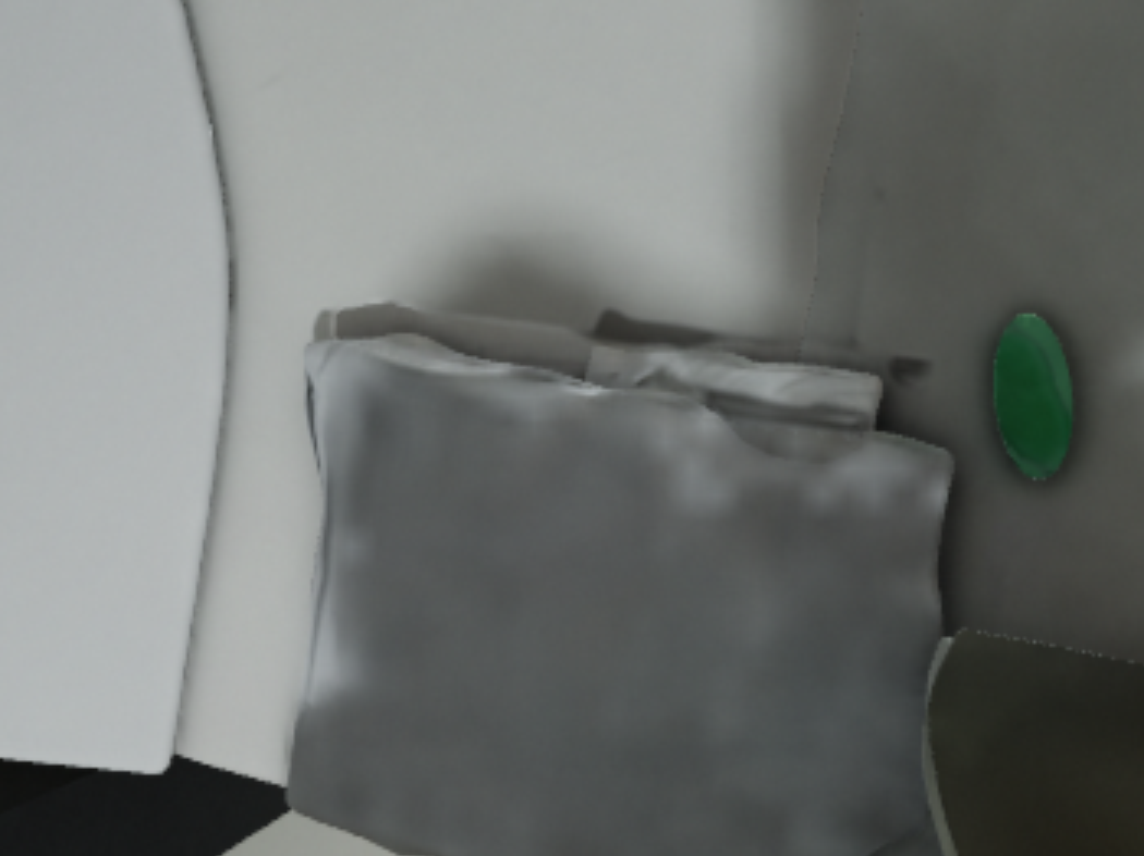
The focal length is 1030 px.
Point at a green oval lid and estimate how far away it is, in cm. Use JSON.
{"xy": [1031, 387], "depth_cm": 38.4}
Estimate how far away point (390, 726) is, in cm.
46.2
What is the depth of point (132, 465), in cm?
50.7
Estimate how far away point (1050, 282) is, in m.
0.385
